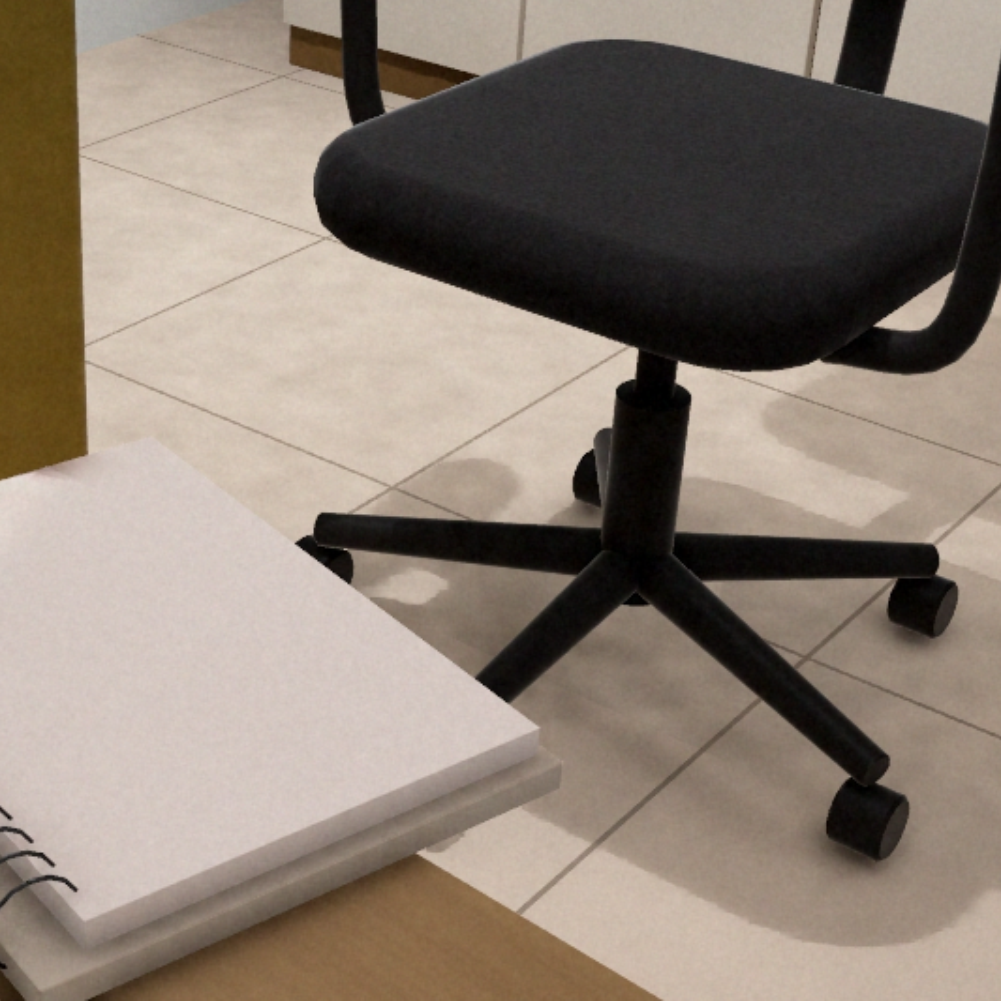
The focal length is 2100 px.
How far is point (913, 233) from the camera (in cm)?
143.0
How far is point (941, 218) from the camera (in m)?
1.459
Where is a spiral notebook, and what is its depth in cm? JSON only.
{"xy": [138, 767], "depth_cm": 42.5}
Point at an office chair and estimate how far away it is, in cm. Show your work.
Pixel: (780, 175)
Endpoints: (321, 222), (931, 373)
Span in pixels = sqrt((931 - 321)^2 + (373 - 222)^2) = 628 px
Actual span ≈ 43.7 cm
Depth = focal length * actual span / span in pixels = 2100 * 43.7 / 628 = 146.1 cm
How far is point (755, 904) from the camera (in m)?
1.526
